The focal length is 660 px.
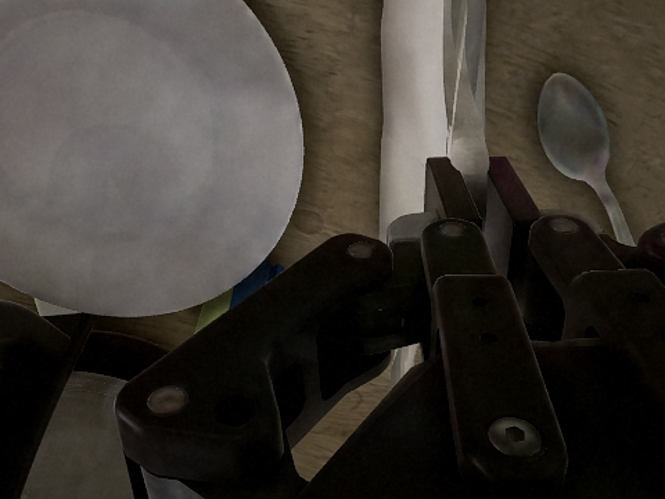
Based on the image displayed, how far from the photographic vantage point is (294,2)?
255 millimetres

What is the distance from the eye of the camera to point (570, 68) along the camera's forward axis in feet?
0.88

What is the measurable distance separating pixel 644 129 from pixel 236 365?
0.25 metres

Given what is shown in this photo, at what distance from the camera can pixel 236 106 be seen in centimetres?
26.8

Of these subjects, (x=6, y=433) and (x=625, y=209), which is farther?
(x=625, y=209)

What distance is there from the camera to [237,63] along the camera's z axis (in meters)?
0.26

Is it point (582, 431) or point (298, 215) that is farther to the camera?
point (298, 215)

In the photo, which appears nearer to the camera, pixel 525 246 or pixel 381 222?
pixel 525 246

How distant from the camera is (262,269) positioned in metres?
0.31

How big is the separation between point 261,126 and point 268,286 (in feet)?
0.55

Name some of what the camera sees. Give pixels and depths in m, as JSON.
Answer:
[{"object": "silver spoon", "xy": [574, 122], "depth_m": 0.279}]

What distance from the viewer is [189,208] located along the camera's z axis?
11.67 inches

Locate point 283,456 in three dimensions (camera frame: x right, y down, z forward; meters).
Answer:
(-0.007, 0.029, 0.091)

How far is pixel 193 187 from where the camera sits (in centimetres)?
29.1

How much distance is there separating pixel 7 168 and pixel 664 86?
280 mm

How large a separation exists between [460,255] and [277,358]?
0.04m

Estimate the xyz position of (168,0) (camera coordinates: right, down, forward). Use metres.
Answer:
(-0.062, -0.093, 0.246)

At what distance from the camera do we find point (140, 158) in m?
0.28
